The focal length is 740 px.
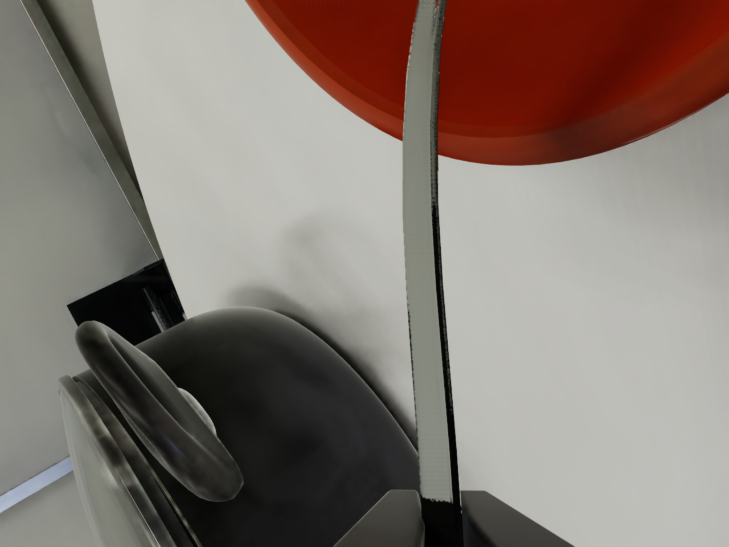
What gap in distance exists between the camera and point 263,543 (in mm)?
282

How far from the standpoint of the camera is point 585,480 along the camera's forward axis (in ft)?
0.796

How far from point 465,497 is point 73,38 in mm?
1282

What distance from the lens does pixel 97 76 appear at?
121.7cm

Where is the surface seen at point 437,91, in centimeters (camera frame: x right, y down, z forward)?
(0.8, -2.1, 8.4)

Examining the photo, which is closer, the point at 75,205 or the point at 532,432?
the point at 532,432

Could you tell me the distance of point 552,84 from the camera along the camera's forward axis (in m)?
0.122

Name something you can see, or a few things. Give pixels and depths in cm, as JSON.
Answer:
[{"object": "cookware", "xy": [113, 473], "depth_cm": 28.5}, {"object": "spoon", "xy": [434, 457], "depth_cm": 8.5}]

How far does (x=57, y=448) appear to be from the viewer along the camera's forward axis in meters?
1.116

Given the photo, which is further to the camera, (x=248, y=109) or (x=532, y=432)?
(x=248, y=109)

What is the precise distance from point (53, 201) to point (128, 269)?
155mm

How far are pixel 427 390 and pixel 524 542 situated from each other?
0.020 metres

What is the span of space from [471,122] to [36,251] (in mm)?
1137

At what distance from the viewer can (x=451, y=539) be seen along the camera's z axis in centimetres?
8.1

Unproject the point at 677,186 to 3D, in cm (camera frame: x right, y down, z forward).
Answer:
(6.9, -1.9, 16.3)

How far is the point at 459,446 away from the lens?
0.999 ft

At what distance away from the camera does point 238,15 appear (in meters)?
0.288

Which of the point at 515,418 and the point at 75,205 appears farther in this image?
the point at 75,205
